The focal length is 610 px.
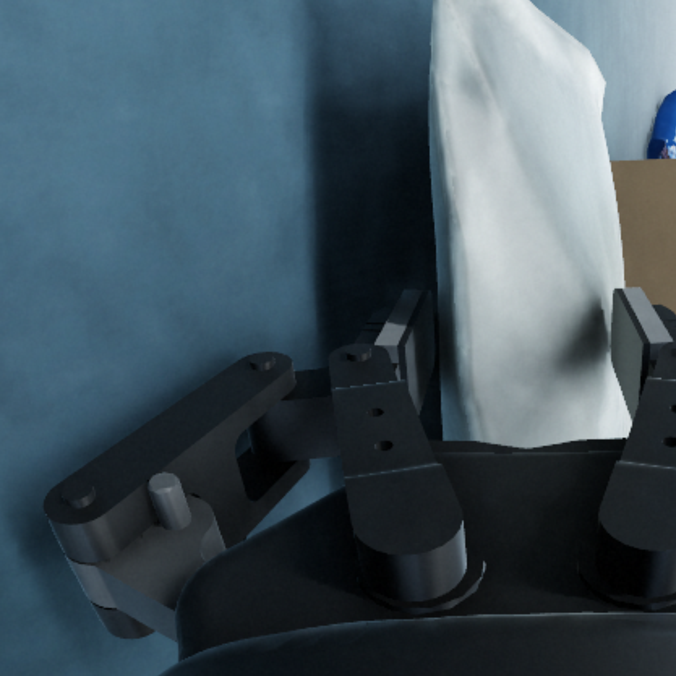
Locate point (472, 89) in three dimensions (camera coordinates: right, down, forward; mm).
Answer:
(27, -51, 115)

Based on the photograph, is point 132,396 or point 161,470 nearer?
point 161,470

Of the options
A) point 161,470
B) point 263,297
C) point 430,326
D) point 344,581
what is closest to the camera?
point 344,581

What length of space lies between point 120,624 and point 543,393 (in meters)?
0.106

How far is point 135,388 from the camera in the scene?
0.112 m

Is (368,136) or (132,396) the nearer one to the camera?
(132,396)

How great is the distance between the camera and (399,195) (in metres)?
0.168

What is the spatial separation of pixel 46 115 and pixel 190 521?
0.212ft

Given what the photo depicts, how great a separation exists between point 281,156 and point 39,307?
2.47 inches

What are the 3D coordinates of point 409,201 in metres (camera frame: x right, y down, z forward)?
(0.021, -0.040, 0.173)

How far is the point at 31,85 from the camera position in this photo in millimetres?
82

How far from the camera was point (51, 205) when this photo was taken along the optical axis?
0.299 ft

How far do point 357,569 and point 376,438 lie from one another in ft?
0.069

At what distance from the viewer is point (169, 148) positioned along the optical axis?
0.107 meters

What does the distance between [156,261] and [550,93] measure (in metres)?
0.106

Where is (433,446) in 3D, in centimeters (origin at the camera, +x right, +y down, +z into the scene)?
(1.4, 1.7, 9.3)

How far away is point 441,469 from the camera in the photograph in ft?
0.236

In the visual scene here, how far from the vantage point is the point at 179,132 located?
10.7cm

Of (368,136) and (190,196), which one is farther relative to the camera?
(368,136)

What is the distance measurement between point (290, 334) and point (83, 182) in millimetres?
63

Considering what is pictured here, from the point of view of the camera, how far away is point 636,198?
0.337 metres

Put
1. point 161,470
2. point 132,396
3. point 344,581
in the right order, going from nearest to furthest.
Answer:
point 344,581 → point 161,470 → point 132,396

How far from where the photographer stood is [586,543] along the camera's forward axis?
65 millimetres
